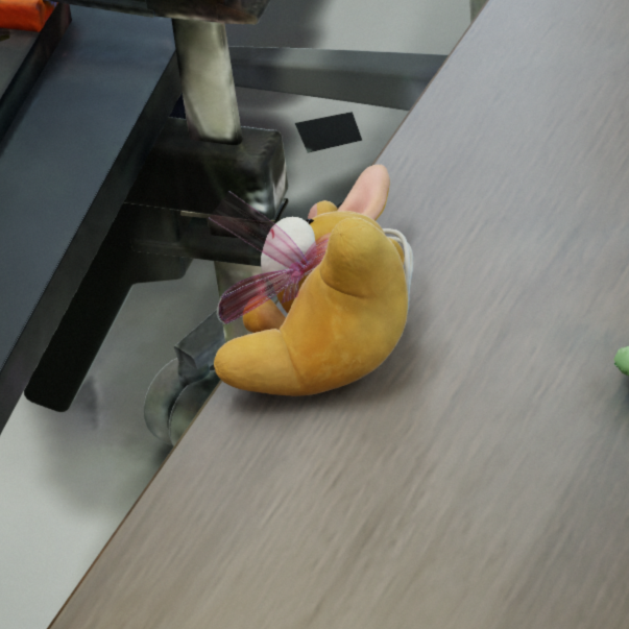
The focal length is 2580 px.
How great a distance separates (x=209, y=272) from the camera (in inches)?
77.61

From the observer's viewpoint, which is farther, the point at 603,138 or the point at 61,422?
the point at 61,422

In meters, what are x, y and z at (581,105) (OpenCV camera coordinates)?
(0.085, -0.066, 0.816)

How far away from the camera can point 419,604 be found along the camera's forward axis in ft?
2.113

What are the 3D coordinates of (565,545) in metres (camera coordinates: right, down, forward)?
(0.064, 0.059, 0.657)

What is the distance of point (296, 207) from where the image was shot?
6.669ft

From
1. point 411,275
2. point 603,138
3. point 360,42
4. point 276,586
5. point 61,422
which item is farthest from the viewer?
point 360,42

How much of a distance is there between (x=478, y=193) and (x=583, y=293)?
0.060 metres

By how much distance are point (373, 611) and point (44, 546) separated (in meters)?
1.113

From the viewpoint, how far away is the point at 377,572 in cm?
65.4

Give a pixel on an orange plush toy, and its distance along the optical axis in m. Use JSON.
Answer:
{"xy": [355, 295], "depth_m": 0.694}

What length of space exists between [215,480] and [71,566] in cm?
104.6

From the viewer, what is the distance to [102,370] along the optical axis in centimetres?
188.4

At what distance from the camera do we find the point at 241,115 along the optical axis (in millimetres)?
2146

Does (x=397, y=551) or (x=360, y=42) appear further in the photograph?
(x=360, y=42)

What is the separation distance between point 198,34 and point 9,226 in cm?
10.0

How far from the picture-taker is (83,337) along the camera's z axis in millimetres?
911

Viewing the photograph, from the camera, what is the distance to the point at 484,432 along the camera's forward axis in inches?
27.32
